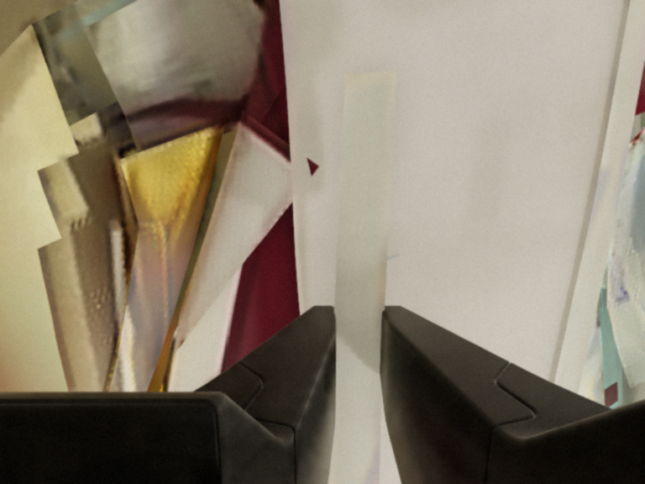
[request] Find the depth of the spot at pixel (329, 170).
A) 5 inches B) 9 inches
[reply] A
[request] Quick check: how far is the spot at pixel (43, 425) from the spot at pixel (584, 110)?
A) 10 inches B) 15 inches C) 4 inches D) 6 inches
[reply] D
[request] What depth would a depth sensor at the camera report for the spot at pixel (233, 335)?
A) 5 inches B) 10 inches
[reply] A
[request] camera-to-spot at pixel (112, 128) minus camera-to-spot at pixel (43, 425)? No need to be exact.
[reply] 4 inches.
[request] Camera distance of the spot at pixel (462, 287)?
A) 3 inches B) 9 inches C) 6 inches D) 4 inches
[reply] C
